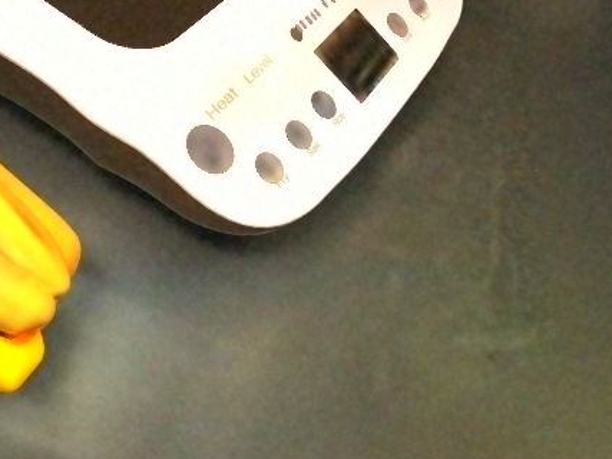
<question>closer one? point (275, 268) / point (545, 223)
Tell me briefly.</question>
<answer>Point (275, 268) is closer.</answer>
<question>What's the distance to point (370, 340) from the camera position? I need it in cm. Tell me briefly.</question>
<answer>Close to 19.3 cm.</answer>
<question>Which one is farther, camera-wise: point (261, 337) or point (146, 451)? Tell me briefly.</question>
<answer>Probably point (261, 337).</answer>
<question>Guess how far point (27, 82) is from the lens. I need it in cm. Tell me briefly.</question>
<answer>Around 16.7 cm.</answer>
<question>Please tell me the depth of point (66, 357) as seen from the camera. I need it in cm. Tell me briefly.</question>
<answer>About 16.3 cm.</answer>
